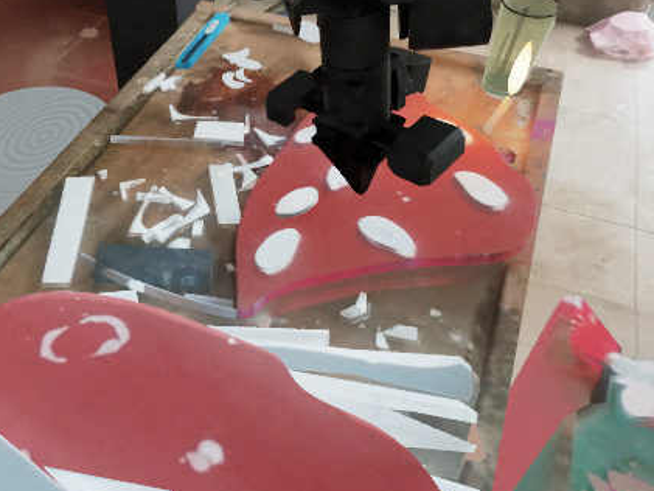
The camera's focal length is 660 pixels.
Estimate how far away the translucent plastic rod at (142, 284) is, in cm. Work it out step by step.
Physical size ~ 16.2 cm
Endpoints: (77, 260), (235, 318)
Size in the image = sqrt((235 - 77)**2 + (318 - 260)**2) = 168 px
Distance = focal length * physical size / size in the image = 660 * 16.2 / 168 = 63.6 cm
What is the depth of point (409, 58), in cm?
60.0
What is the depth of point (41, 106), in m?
1.019
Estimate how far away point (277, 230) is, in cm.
65.2
